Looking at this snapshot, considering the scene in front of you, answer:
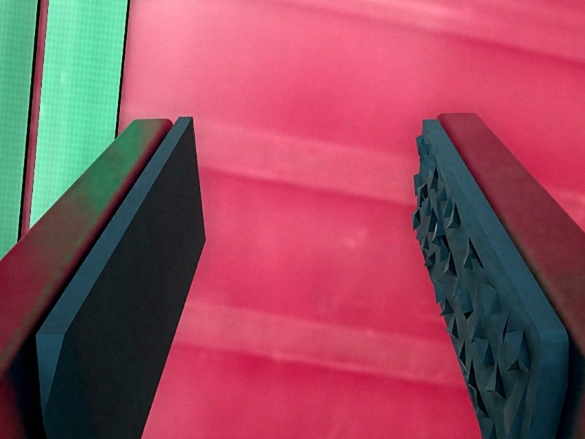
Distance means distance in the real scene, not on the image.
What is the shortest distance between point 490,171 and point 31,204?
9.4cm

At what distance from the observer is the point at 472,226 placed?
61 mm

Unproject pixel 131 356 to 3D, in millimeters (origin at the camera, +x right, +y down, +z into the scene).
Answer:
(-15, 13, 59)

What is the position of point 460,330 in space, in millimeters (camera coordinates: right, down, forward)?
(18, 12, 67)

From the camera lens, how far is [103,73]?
0.13 metres

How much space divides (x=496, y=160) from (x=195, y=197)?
0.04 metres

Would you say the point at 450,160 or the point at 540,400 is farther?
the point at 450,160

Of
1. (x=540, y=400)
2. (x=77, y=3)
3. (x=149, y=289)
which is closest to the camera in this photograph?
(x=540, y=400)

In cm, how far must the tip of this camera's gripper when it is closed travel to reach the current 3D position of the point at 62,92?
6.0

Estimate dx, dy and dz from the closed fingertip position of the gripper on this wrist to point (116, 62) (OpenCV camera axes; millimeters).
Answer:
(-37, -25, 31)

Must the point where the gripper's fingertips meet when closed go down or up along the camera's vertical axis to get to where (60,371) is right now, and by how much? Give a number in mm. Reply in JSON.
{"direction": "down", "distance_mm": 17}

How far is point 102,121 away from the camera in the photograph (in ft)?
0.41

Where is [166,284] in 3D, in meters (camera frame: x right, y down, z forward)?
(-0.015, 0.008, 0.073)

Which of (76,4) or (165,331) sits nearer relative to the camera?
(165,331)

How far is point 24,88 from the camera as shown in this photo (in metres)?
0.12

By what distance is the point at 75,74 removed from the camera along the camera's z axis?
0.13 m

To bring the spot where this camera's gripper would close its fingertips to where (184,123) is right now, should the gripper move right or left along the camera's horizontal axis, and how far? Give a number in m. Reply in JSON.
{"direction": "left", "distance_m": 0.017}

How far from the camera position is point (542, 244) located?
54 mm

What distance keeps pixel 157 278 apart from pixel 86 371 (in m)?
0.02

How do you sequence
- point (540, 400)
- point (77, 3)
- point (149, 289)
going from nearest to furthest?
point (540, 400), point (149, 289), point (77, 3)

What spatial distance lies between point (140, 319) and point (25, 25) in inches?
3.39

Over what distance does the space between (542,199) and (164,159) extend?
0.139 ft

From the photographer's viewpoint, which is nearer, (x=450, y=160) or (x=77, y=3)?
(x=450, y=160)

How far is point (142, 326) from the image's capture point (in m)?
0.06

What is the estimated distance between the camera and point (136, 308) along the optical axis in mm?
61

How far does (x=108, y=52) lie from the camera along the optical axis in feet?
0.41
